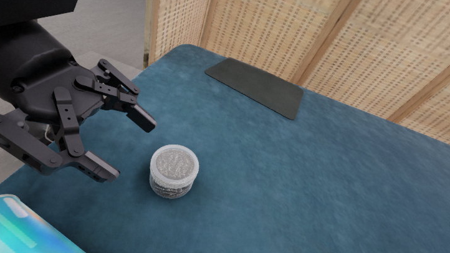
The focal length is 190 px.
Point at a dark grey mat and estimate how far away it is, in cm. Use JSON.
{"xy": [271, 88], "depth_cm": 54.3}
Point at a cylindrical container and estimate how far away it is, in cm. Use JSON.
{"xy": [172, 192], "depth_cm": 23.1}
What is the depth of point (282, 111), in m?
0.471
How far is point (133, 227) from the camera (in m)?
0.208
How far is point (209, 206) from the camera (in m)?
0.250
